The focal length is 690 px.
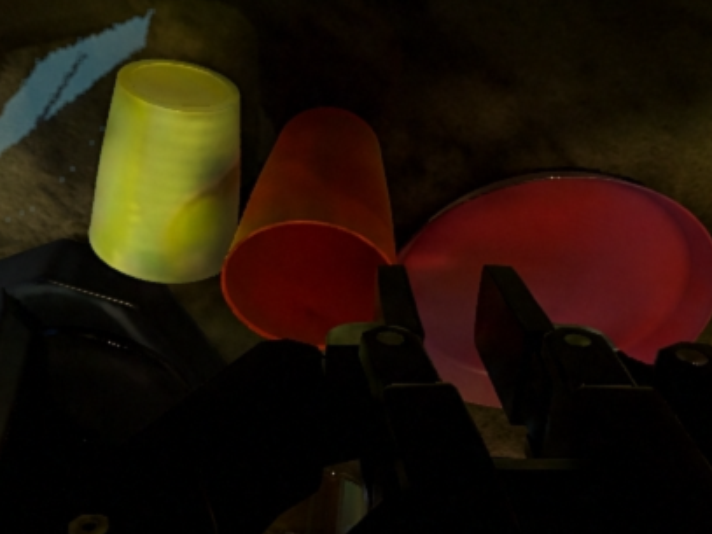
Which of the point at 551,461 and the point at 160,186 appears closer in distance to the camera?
the point at 551,461

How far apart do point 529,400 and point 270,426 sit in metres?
0.05

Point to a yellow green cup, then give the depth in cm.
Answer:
[160,109], 29.1 cm

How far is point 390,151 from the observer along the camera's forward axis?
36.4cm

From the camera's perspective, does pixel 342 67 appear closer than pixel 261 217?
No

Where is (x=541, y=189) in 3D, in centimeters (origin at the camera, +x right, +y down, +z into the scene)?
(9.7, -4.0, 37.3)

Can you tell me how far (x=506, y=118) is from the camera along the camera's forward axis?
349 millimetres

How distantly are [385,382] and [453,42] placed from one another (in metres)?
0.25

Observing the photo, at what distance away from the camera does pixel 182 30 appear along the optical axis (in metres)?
0.33

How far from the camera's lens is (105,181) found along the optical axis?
0.32 meters

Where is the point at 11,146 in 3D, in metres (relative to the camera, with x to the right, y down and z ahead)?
(-0.186, -0.065, 0.372)

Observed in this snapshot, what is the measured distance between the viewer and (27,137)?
36.7 cm

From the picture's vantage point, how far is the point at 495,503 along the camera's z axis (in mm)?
81

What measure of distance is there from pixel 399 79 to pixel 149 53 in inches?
4.70

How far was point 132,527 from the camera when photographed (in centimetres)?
7.9

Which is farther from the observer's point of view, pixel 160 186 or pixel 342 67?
pixel 342 67

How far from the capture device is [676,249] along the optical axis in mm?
396

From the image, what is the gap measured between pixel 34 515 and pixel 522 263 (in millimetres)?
355
